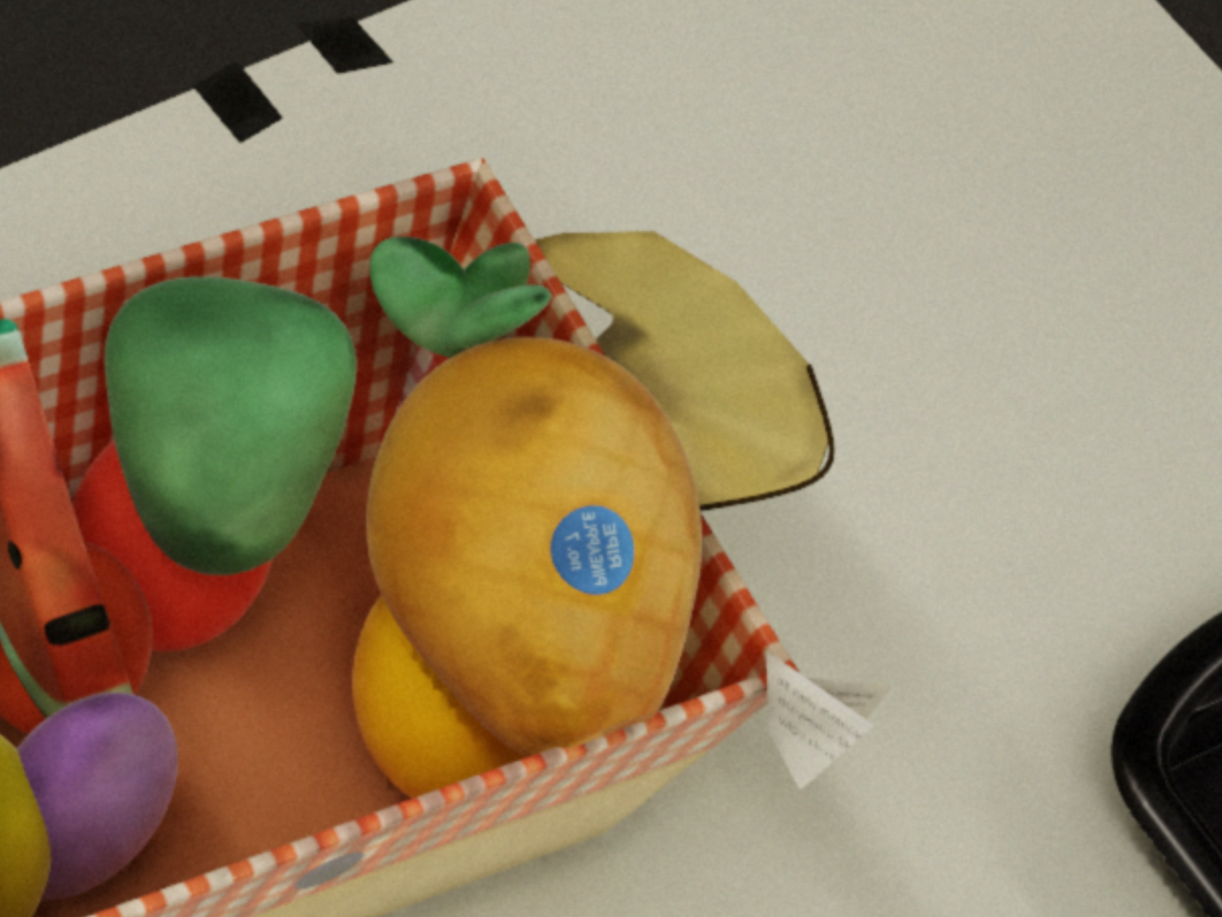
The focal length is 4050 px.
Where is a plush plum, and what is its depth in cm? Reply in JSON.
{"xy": [71, 762], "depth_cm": 100.3}
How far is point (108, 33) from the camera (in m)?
2.244
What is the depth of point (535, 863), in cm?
109.1
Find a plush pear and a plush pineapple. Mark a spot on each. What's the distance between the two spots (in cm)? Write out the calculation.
Plush pear: at (205, 482), depth ~ 101.4 cm
Plush pineapple: at (490, 509), depth ~ 99.1 cm
Difference in the image plane ~ 7.1 cm
Depth difference = 101.4 - 99.1 = 2.3 cm
Total distance = sqrt(difference in the image plane**2 + depth difference**2) = sqrt(7.1**2 + 2.3**2) = 7.5 cm
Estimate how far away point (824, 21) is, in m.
1.285
